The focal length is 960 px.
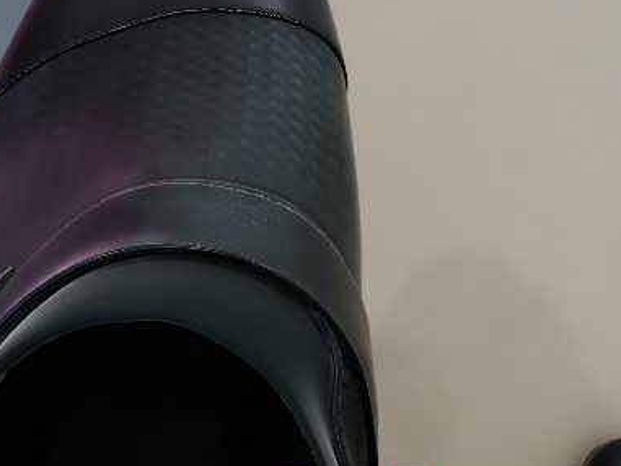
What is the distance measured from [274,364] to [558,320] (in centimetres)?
27.2

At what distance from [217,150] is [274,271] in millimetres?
41

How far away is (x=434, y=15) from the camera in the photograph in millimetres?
431

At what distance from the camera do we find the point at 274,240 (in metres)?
0.155

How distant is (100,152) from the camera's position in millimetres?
191

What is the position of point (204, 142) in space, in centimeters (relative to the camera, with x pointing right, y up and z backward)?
(-2.0, 1.7, -18.3)

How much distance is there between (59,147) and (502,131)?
25.2 centimetres

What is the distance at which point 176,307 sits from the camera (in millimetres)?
132

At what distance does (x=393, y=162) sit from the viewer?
0.404 meters

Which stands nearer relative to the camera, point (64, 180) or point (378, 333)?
point (64, 180)

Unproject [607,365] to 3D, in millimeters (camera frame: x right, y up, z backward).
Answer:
(119, -53, -379)

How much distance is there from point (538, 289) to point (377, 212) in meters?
0.073

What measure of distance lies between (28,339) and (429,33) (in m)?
0.326

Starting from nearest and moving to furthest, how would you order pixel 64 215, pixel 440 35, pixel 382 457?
pixel 64 215, pixel 382 457, pixel 440 35

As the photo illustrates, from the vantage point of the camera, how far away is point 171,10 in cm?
22.7

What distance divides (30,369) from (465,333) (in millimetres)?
207

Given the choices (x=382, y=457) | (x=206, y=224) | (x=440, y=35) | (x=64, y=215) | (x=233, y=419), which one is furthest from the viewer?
(x=440, y=35)

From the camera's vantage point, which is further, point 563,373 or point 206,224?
point 563,373

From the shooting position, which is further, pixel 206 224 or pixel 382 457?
pixel 382 457

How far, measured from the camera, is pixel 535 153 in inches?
16.14

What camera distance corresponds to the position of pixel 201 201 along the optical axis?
15.8 centimetres

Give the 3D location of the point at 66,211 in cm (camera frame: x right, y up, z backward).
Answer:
(-4.5, 0.4, -17.6)

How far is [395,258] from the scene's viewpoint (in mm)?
389
